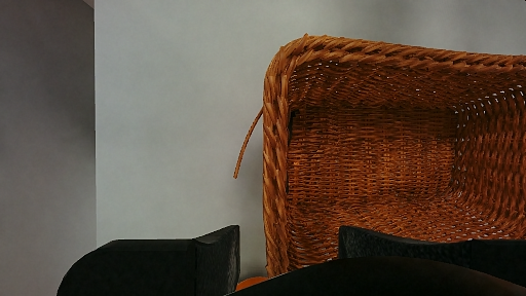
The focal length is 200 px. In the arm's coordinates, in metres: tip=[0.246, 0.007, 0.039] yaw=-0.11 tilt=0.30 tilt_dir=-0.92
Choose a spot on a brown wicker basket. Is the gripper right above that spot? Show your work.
Brown wicker basket: at (489, 156)
Spot straight below the gripper: (273, 218)
Error right in the image ≈ 0.273 m
Error up in the image ≈ 0.019 m
Image right, in the arm's axes = (cos(yaw), sin(yaw)) = (cos(-0.11), sin(-0.11)) = (0.994, -0.110)
Image up, in the arm's axes = (-sin(yaw), cos(yaw)) = (0.110, 0.994)
Move = error right × image right + error up × image up = 0.273 × (0.994, -0.110) + 0.019 × (0.110, 0.994) = (0.273, -0.011) m
Target = tip + move = (0.246, 0.007) + (0.273, -0.011) = (0.519, -0.004) m
Distance to move = √(0.273² + (-0.011)²) = 0.273 m
Lined up (within 0.02 m)? 0.273 ≥ 0.02, so no
